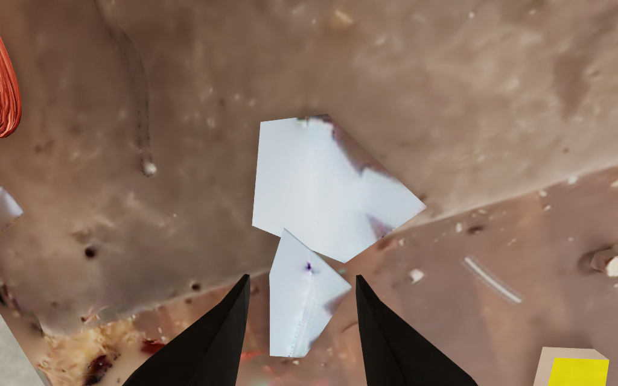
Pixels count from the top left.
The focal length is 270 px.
### Now find how far the white scrap at <299, 284> is from the small brown faceted block at <604, 261>. Measure in millimeters. Write numbers in words.
One hundred seventy-two millimetres.

### Checking: how far is the white scrap at <299, 284> from my camera right now, in millimeters? Write numbers in words.
One hundred sixty-three millimetres.

### is the small brown faceted block at <604, 261> further away than 300 millimetres from cam
(yes/no)
No.

### Point <402, 367> from point <298, 118>, distance, in millimeters? Write numbers in words.
One hundred twenty millimetres.

### How far does the camera sit from point <407, 217>, in millimeters? Write numbers in words.
One hundred fifty-six millimetres.

### Tell me the distance from the viewpoint to point <298, 158>. Measure in millimeters. Write numbers in words.
One hundred fifty-three millimetres.

